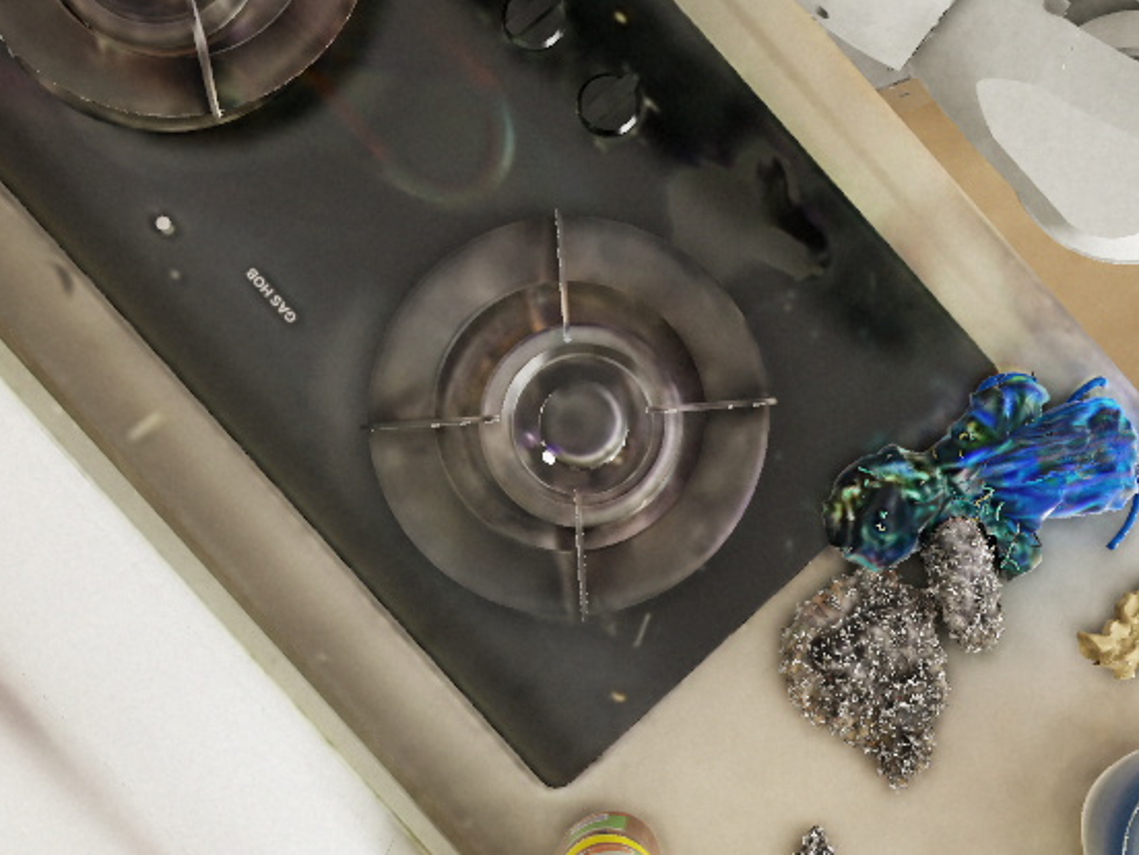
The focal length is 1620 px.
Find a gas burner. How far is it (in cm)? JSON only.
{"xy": [417, 335], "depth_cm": 101.5}
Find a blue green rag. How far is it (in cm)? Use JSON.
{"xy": [1012, 447], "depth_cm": 106.4}
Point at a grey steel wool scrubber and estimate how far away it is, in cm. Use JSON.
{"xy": [865, 672], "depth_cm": 105.1}
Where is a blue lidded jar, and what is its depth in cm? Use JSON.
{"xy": [1098, 806], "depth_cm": 102.3}
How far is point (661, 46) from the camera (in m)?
1.086
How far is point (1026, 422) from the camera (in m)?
1.073
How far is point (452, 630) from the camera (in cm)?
104.5
